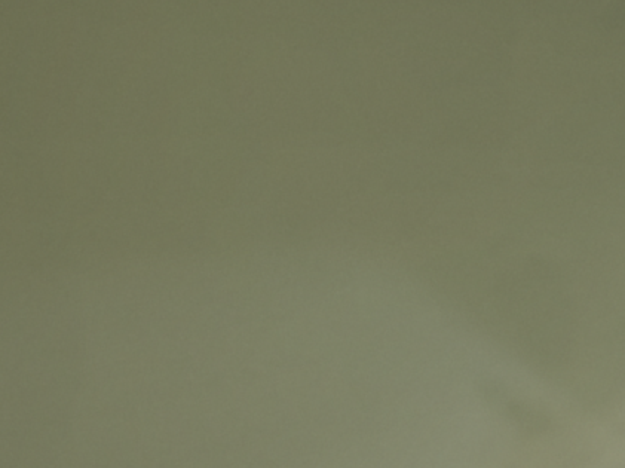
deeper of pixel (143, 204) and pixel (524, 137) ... pixel (524, 137)
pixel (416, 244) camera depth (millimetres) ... 121
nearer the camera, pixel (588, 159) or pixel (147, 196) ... pixel (147, 196)
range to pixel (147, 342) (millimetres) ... 96
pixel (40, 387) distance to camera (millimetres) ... 89
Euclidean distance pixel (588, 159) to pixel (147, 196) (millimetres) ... 98
